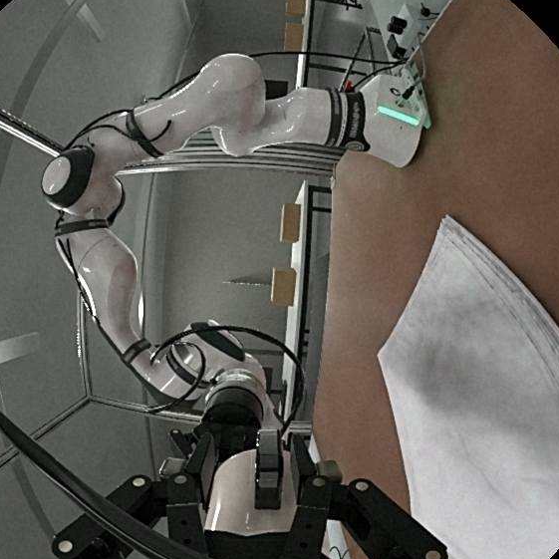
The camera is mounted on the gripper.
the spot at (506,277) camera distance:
226 mm.
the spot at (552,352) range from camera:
148 mm.
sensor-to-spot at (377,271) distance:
634 mm.
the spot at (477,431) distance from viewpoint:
220 mm.
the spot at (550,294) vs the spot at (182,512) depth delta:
104 mm.
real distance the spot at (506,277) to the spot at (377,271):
409 mm.
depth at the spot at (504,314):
222 mm.
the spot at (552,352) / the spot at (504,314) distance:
79 mm.
